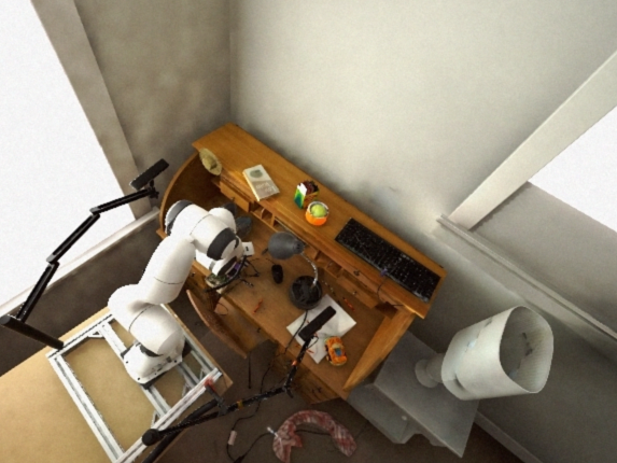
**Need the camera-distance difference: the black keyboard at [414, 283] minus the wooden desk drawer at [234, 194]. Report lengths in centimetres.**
about -33 cm

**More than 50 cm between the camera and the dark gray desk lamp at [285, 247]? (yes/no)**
yes

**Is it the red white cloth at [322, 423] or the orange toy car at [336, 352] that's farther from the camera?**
the red white cloth

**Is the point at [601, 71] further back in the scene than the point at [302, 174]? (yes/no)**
no

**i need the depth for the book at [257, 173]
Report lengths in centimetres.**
about 130 cm

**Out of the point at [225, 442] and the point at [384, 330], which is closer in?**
the point at [384, 330]

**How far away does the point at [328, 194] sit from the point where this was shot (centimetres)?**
about 135 cm

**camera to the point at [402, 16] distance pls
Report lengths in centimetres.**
about 88 cm

